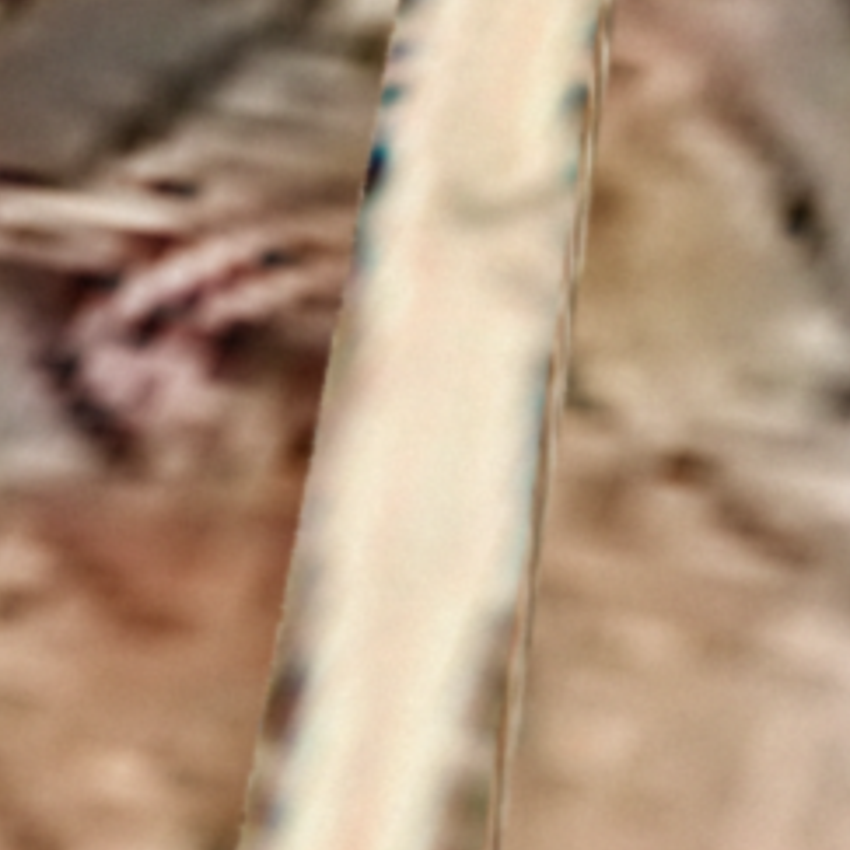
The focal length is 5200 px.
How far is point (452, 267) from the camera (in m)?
0.360
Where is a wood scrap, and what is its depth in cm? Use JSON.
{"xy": [369, 746], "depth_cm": 32.2}
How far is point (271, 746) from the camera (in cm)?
32.2
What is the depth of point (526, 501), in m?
0.341
